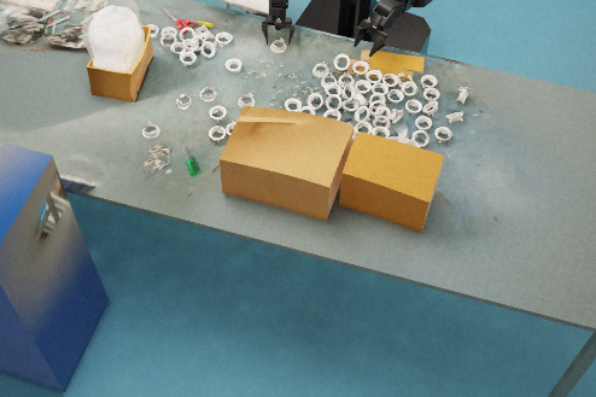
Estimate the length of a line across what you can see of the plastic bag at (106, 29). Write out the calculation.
Real size: about 21.0 cm
Edges: (83, 36), (141, 21)
Apparent size = sqrt((141 - 83)^2 + (36 - 21)^2) = 60 px
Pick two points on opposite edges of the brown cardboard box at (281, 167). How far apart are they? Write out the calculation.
Real size: about 32.6 cm
Edges: (271, 204), (297, 111)
Apparent size = sqrt((297 - 271)^2 + (204 - 111)^2) = 97 px
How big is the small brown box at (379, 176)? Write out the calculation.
Real size: about 29.9 cm
Edges: (345, 165), (434, 195)
Apparent size = sqrt((434 - 345)^2 + (195 - 165)^2) = 94 px
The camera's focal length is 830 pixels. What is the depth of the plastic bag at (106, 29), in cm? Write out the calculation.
Depth = focal length * real size / apparent size = 830 * 21.0 / 60 = 290.5 cm
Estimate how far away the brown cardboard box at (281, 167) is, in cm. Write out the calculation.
Depth = focal length * real size / apparent size = 830 * 32.6 / 97 = 278.9 cm
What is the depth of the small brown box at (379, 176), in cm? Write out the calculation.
Depth = focal length * real size / apparent size = 830 * 29.9 / 94 = 264.0 cm
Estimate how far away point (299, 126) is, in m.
2.761
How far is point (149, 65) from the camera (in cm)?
316.2
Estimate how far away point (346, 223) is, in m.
2.772
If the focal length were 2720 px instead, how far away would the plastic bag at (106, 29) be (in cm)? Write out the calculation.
Depth = focal length * real size / apparent size = 2720 * 21.0 / 60 = 952.0 cm
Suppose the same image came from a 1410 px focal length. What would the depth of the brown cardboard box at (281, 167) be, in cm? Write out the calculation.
Depth = focal length * real size / apparent size = 1410 * 32.6 / 97 = 473.9 cm
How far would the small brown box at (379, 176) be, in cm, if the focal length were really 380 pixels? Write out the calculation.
Depth = focal length * real size / apparent size = 380 * 29.9 / 94 = 120.9 cm
